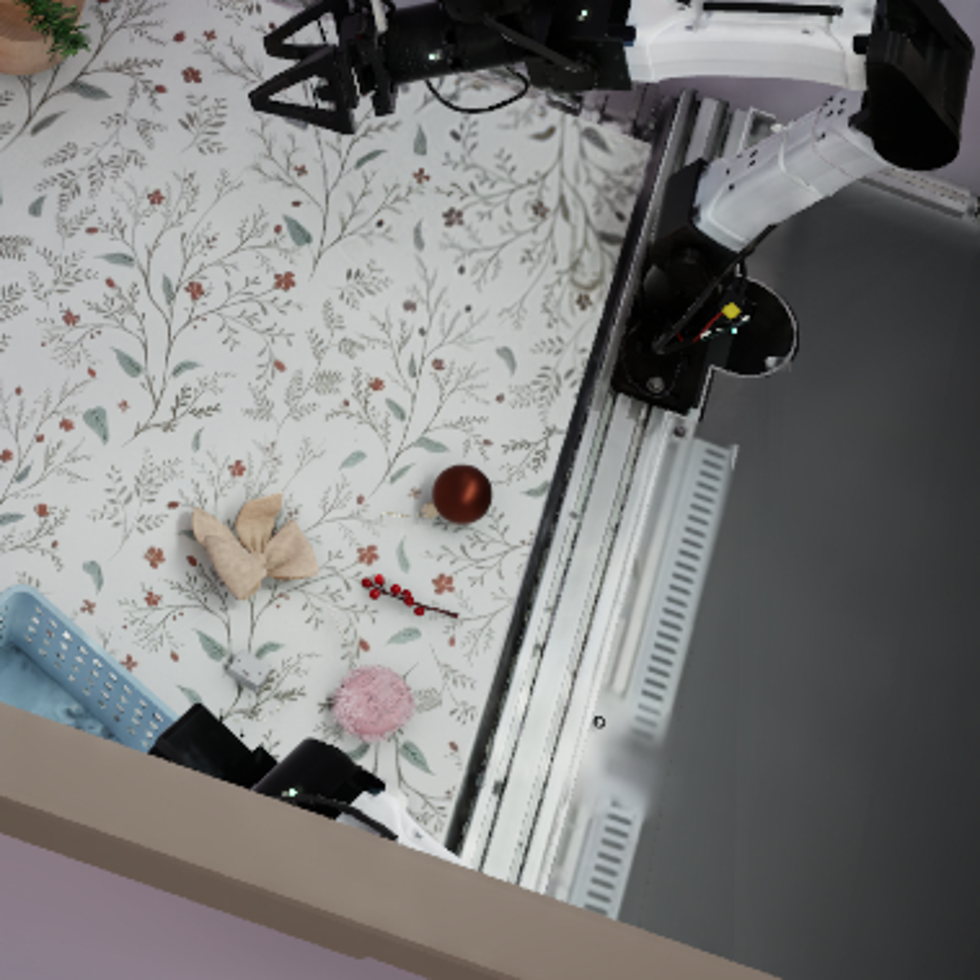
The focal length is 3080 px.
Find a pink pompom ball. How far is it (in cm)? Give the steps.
Position in the image: (376, 699)
Opposite edges: (341, 683), (410, 691)
Apparent size = √((410 − 341)² + (691 − 683)²) = 69 px
Actual size ≈ 5.3 cm
Distance = focal length × actual size ÷ apparent size = 3080 × 5.3 ÷ 69 = 236.6 cm
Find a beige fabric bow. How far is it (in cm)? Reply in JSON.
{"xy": [272, 554], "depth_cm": 237.8}
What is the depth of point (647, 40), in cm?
224.4
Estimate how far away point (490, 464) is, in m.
2.471
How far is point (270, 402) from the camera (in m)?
2.458
